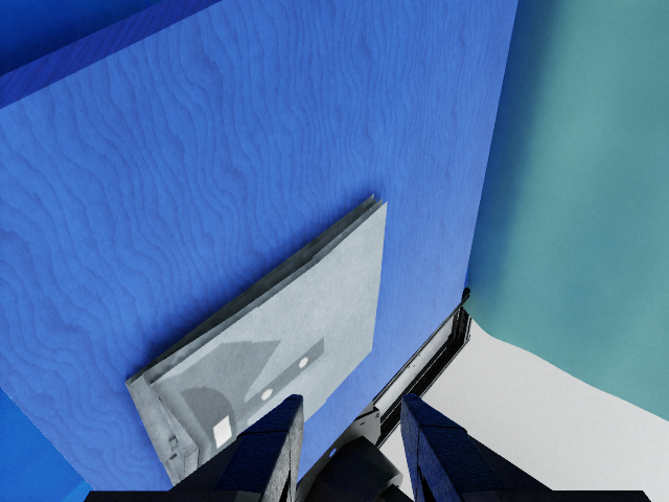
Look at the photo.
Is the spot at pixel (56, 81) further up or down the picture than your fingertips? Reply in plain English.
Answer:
The spot at pixel (56, 81) is further up in the picture.
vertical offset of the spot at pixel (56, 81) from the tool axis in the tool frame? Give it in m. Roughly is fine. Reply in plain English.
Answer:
In the gripper's frame, the vertical correction needed to align with the spot at pixel (56, 81) is 0.10 m up.
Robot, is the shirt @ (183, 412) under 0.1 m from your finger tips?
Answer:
No.
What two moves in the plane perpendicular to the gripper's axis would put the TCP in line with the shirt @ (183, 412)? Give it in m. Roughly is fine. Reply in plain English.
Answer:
It's 0.09 m to the left and 0.08 m down.
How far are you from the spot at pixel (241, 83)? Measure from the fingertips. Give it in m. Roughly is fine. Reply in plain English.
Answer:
0.17 m.
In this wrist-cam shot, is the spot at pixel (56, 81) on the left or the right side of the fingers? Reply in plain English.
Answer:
Left.
